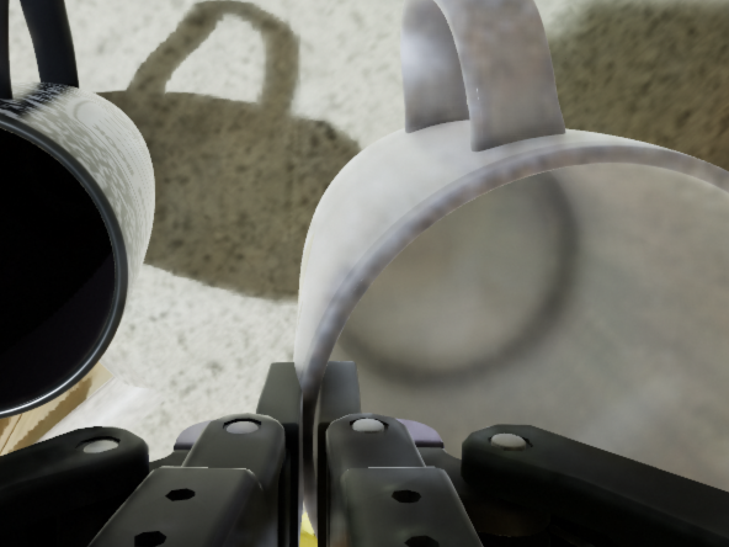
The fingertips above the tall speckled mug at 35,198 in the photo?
No.
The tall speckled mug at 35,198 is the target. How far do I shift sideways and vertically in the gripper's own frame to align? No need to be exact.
Left: 13 centimeters and up: 3 centimeters.
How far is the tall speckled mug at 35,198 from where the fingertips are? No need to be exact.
23 centimeters.
